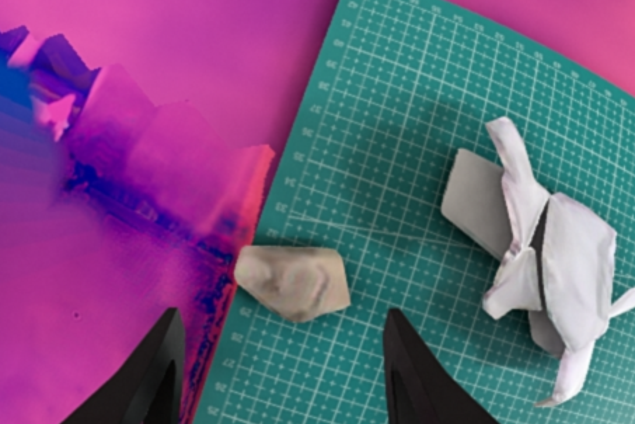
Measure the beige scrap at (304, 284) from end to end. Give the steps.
Physical size ~ 3.8 cm
Opposite edges: (238, 284), (347, 284)
Apparent size = 347 - 238 = 109 px
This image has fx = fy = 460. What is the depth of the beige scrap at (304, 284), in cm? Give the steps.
Distance from the camera = focal length * physical size / apparent size = 460 * 3.8 / 109 = 16.0 cm
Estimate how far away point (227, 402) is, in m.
0.164
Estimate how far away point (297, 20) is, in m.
0.177
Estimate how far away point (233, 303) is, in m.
0.166
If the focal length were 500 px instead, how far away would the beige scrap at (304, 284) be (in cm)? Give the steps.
Distance from the camera = focal length * physical size / apparent size = 500 * 3.8 / 109 = 17.4 cm
